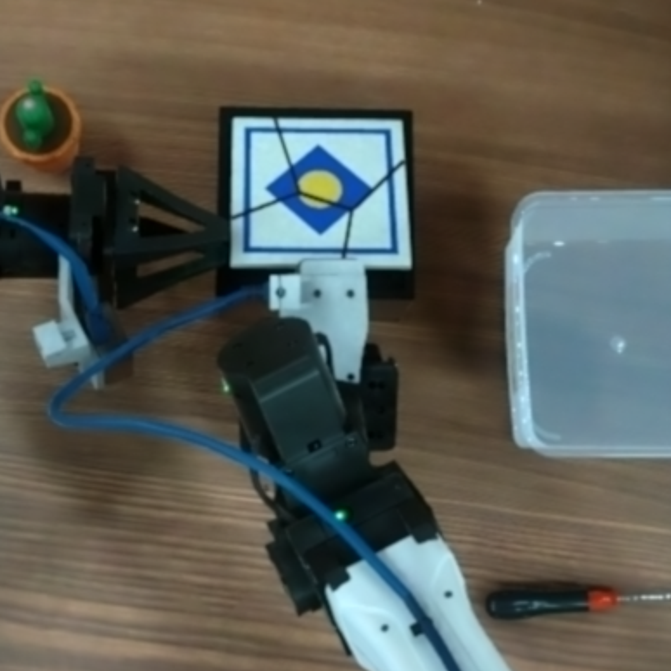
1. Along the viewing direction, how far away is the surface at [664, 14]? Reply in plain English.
The camera is 1020 millimetres from the surface at [664, 14].
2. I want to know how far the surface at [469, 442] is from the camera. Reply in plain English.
About 952 millimetres from the camera.
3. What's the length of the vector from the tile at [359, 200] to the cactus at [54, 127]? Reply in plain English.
roughly 235 millimetres
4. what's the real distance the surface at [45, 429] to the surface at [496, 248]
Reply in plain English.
I'd say 369 millimetres.
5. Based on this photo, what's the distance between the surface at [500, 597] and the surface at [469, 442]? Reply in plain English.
Somewhere around 115 millimetres.
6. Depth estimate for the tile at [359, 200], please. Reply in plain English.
Somewhere near 861 millimetres.
